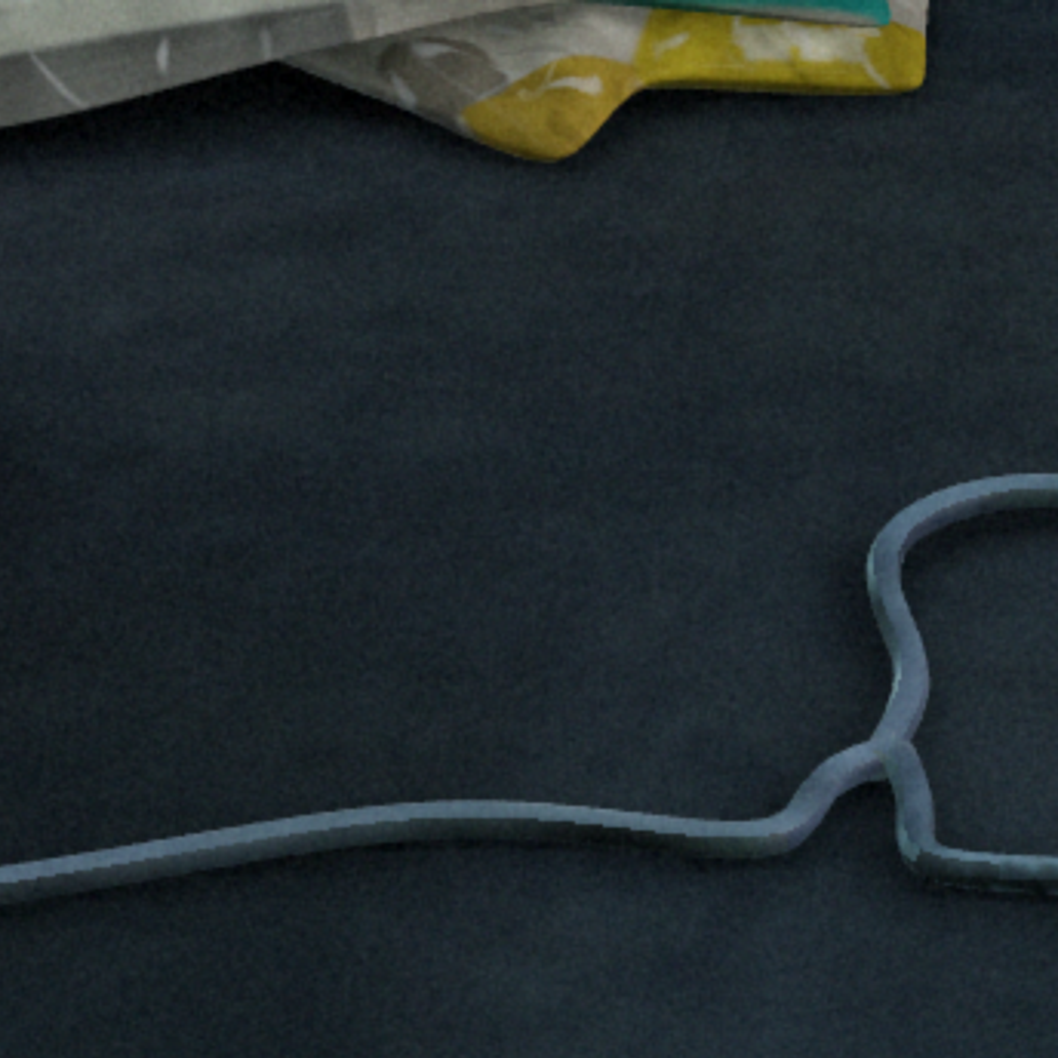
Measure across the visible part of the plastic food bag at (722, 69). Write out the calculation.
Actual size ≈ 8.5 cm
Edge pixels: (377, 98), (925, 52)
Apparent size = sqrt((925 - 377)^2 + (98 - 52)^2) = 550 px
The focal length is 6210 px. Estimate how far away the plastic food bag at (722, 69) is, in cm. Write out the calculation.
Distance from the camera = focal length * actual size / apparent size = 6210 * 8.5 / 550 = 96.0 cm
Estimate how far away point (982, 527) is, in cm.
80.6
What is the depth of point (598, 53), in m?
0.94
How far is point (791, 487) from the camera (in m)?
0.82
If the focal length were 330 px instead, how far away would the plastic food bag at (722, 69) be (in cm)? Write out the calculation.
Distance from the camera = focal length * actual size / apparent size = 330 * 8.5 / 550 = 5.1 cm
